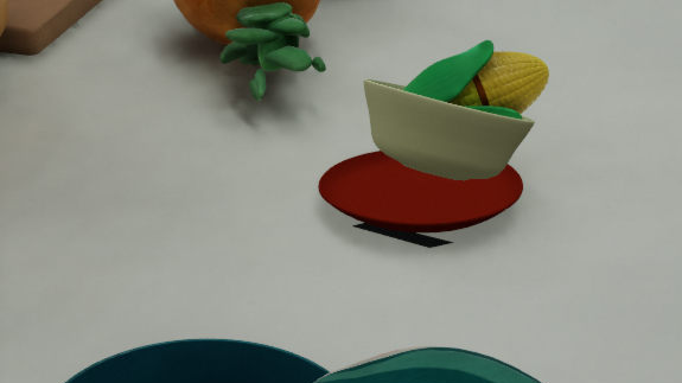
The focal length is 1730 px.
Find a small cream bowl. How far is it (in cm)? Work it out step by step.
Pixel: (434, 122)
Opposite edges: (370, 117), (512, 154)
Apparent size = sqrt((512 - 370)^2 + (154 - 117)^2) = 147 px
Physical size ≈ 6.8 cm
Distance = focal length * physical size / apparent size = 1730 * 6.8 / 147 = 80.0 cm
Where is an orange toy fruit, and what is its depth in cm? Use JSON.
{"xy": [241, 8], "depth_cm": 93.9}
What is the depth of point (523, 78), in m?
0.81
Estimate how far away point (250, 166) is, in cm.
85.0
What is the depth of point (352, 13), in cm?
104.1
